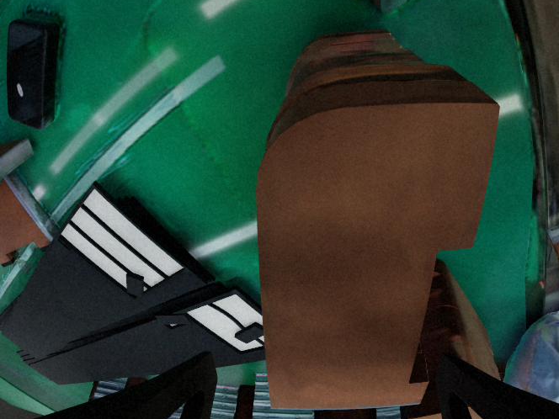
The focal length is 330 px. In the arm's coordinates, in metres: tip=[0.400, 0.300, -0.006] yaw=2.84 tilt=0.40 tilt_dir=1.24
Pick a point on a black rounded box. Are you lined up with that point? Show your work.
Black rounded box: pixel (31, 45)
Going straight down, the gripper lands at: (327, 359)
Error right in the image ≈ -0.183 m
Error up in the image ≈ 0.117 m
Image right, in the arm's axes = (cos(yaw), sin(yaw)) = (cos(2.84), sin(2.84)) = (-0.955, 0.297)
Image up, in the arm's axes = (-sin(yaw), cos(yaw)) = (-0.297, -0.955)
Move = error right × image right + error up × image up = -0.183 × (-0.955, 0.297) + 0.117 × (-0.297, -0.955) = (0.140, -0.166) m
Goal = tip + move = (0.400, 0.300) + (0.140, -0.166) = (0.540, 0.134) m
Distance to move = √(0.140² + (-0.166)²) = 0.217 m
Lined up (within 0.02 m)? 0.217 ≥ 0.02, so no
